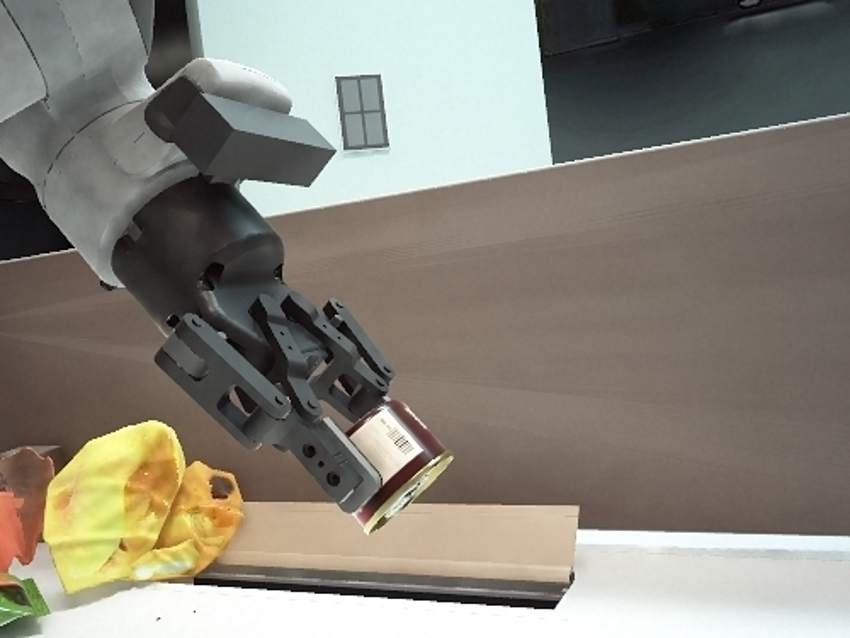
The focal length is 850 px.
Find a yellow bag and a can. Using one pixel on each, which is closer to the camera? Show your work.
Yellow bag: at (114, 480), depth ≈ 79.8 cm
Can: at (405, 473), depth ≈ 36.2 cm
Comparison: 36.2 < 79.8
Closer: can
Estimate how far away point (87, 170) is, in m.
0.401
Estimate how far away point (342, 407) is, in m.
0.427
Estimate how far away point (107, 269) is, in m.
0.423
